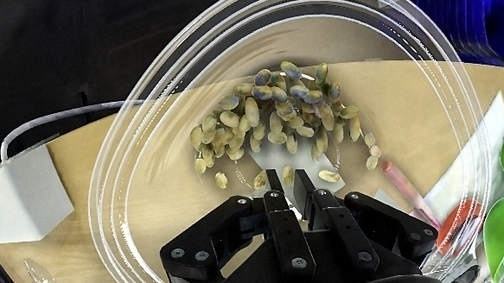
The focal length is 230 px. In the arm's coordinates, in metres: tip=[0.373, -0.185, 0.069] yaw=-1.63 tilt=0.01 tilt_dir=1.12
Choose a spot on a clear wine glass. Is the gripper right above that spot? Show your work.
Clear wine glass: pixel (44, 279)
Going straight down, the gripper lands at: (281, 174)
Error right in the picture: about -0.353 m
Error up in the picture: about -0.177 m
Picture right, in the arm's axes = (cos(yaw), sin(yaw)) = (cos(-1.63), sin(-1.63)) = (-0.059, -0.998)
Picture up, in the arm's axes = (-sin(yaw), cos(yaw)) = (0.998, -0.059)
Move = error right * picture right + error up * picture up = -0.353 * (-0.059, -0.998) + (-0.177) * (0.998, -0.059) = (-0.156, 0.363) m
New position = tip + move = (0.373, -0.185) + (-0.156, 0.363) = (0.217, 0.178) m
Distance to move = sqrt((-0.156)^2 + 0.363^2) = 0.395 m
Lined up (within 0.02 m)? 0.395 >= 0.02, so no
